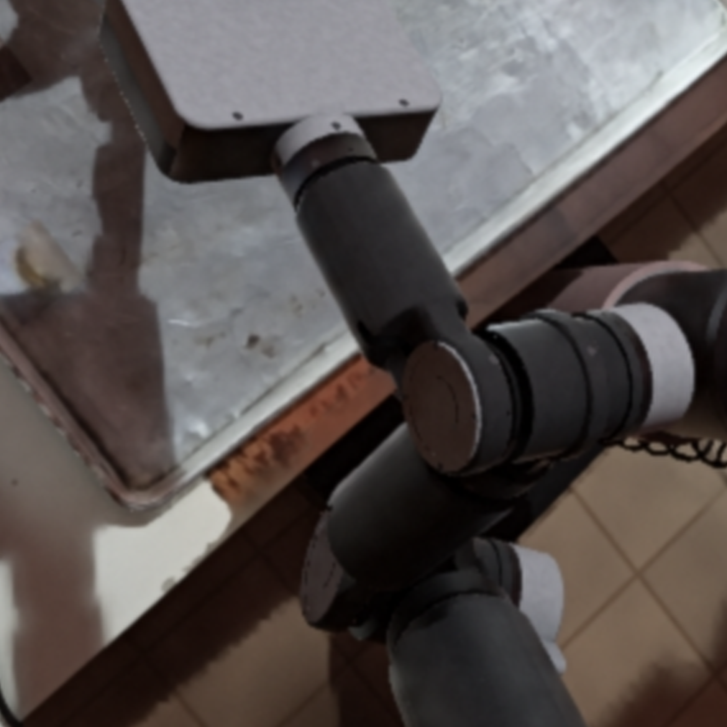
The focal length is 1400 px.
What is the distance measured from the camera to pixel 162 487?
40.61 inches

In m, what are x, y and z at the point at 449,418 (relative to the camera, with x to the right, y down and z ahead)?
(0.036, 0.022, 0.586)

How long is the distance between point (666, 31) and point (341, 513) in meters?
0.60

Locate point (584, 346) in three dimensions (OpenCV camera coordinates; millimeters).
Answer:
(94, -7, 597)

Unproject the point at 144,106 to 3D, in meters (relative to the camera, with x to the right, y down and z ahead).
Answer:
(-0.103, -0.121, 0.651)

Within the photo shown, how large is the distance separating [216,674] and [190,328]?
1.01m

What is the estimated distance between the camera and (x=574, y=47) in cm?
112.2

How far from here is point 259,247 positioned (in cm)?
105.7

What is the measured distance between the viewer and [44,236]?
101.4cm

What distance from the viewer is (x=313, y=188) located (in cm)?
62.8

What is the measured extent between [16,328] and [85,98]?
17.5 cm

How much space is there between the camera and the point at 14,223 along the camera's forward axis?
1.01 m

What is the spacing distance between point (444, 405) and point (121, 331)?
0.49m

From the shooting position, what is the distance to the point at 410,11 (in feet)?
3.55

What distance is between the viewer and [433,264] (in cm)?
60.6

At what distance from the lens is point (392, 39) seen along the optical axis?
2.305 feet

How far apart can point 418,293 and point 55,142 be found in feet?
1.66
